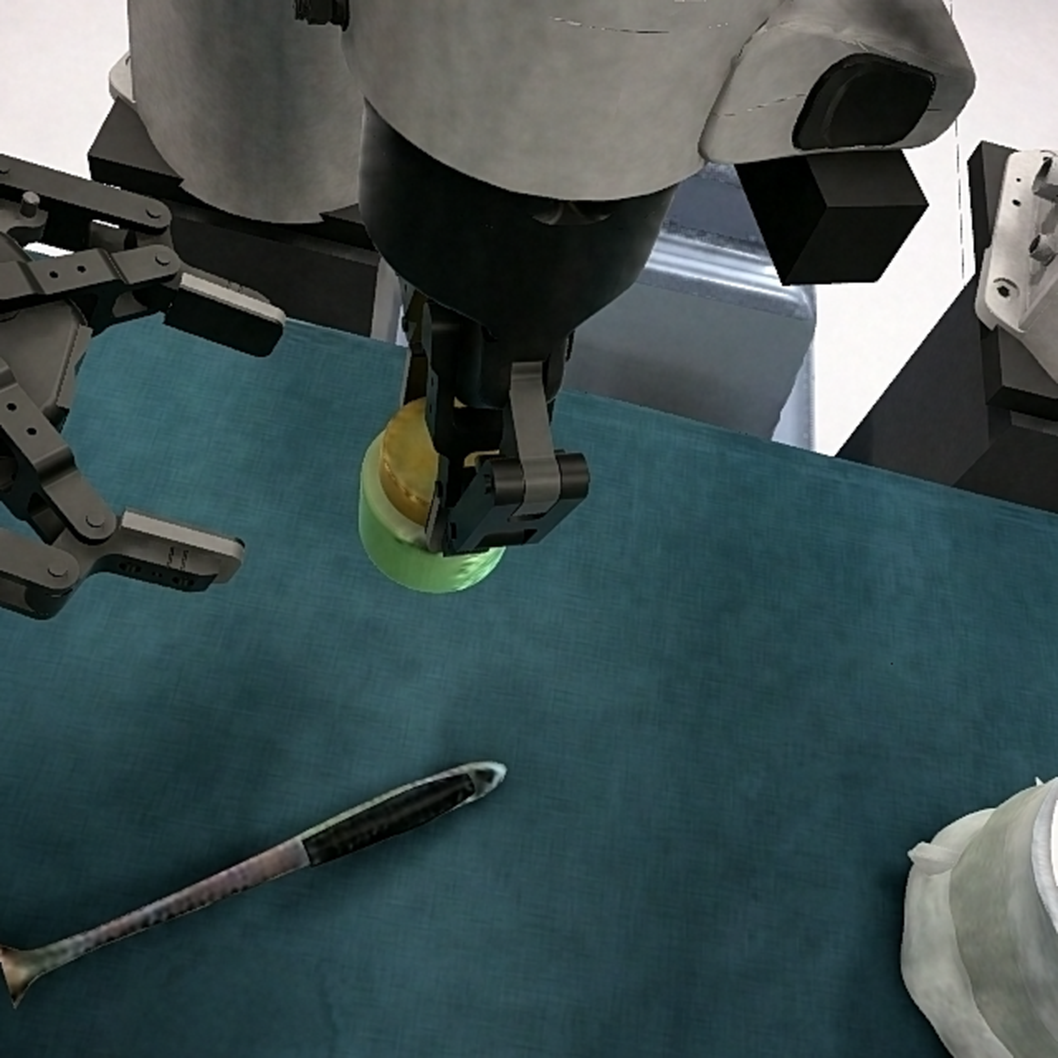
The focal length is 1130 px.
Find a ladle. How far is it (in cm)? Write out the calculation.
Pixel: (281, 858)
Endpoints: (4, 977), (484, 762)
Apparent size = √((484 - 4)² + (977 - 762)²) = 526 px
True size ≈ 18.8 cm
Distance from the camera = focal length · true size / apparent size = 1130 · 18.8 / 526 = 40.4 cm
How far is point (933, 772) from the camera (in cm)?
51.1
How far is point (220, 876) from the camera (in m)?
0.410
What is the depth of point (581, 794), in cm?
47.5
